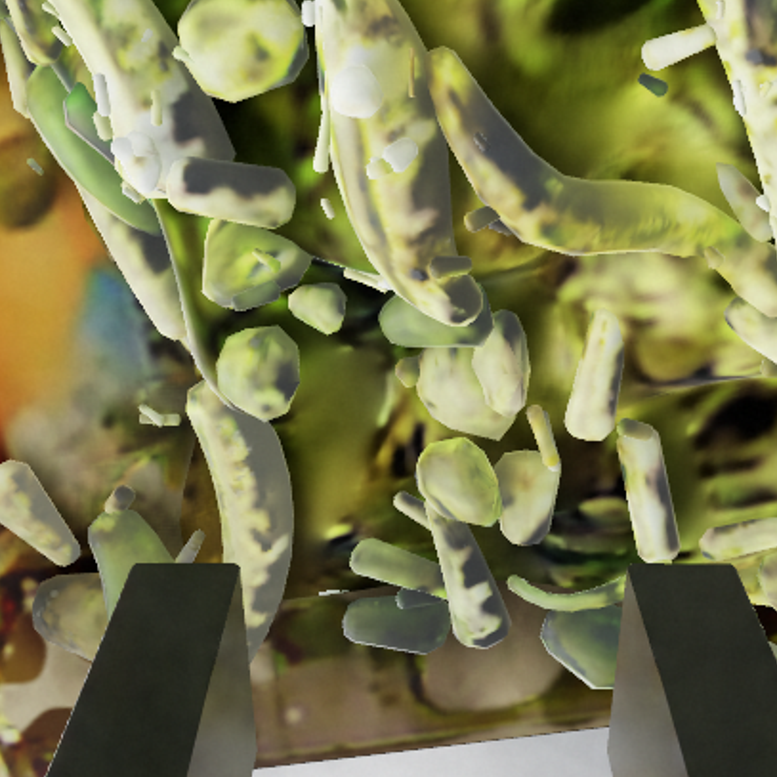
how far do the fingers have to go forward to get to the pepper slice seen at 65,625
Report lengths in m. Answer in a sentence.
It's 0.141 metres.
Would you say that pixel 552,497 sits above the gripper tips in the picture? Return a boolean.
True.
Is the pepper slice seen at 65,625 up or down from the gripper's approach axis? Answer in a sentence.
Move the gripper down.
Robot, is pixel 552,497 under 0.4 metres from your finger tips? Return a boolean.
True
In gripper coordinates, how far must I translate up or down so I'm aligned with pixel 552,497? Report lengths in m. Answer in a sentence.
For the arm to point straight at pixel 552,497, its up/down shift in the gripper's own frame is 0.070 metres down.
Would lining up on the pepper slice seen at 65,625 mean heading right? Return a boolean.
False
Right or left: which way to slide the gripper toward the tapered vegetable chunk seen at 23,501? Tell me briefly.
Easy: left.
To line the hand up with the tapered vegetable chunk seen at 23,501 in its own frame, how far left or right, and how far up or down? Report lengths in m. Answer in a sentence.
It's 0.087 metres left and 0.083 metres down in the gripper's frame.
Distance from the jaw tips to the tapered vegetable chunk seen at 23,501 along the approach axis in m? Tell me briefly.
0.147 metres from the fingertips.
